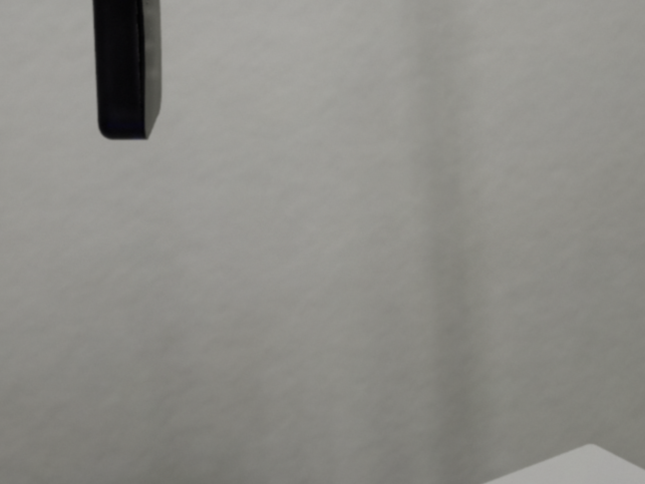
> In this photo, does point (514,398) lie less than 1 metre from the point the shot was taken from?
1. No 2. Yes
1
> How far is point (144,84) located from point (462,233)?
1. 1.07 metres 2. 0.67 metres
1
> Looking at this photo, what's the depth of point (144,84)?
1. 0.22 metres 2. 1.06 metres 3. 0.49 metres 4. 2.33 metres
3
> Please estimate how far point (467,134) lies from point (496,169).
0.03 metres
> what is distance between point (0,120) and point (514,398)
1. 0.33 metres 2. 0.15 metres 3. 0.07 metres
1
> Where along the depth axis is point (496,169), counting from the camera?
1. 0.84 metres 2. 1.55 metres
2
